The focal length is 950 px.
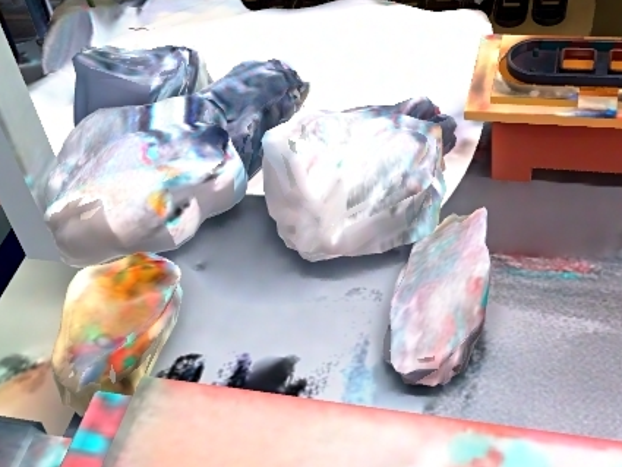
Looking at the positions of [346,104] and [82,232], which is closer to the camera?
[82,232]

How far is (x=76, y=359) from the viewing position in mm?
615

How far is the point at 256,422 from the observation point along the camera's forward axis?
0.473m

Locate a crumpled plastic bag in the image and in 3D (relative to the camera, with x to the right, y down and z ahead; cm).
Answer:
(125,179), at (-13.4, -3.9, 68.6)

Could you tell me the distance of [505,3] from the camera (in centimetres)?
140.8

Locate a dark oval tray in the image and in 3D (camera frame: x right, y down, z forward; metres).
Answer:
[501,10], at (0.276, -0.323, 1.389)

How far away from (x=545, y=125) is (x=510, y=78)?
47mm

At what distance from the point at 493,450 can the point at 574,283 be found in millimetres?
258

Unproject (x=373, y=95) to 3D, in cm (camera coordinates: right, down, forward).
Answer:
(5.6, -12.3, 85.3)

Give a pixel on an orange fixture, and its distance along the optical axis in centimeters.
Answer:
(537, 116), 69.9 centimeters

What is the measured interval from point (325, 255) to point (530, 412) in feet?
0.605

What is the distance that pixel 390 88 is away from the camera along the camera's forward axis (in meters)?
0.858

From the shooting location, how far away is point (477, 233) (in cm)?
66.0

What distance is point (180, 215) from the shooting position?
71.3cm

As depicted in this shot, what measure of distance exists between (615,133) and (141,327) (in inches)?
14.45

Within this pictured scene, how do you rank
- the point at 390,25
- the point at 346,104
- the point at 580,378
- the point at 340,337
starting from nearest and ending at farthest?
1. the point at 580,378
2. the point at 340,337
3. the point at 346,104
4. the point at 390,25

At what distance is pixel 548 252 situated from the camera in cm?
69.8

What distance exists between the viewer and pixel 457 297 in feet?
2.068

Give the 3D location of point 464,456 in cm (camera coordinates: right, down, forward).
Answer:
(7.1, 10.3, 44.5)

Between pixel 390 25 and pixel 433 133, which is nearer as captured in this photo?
pixel 433 133
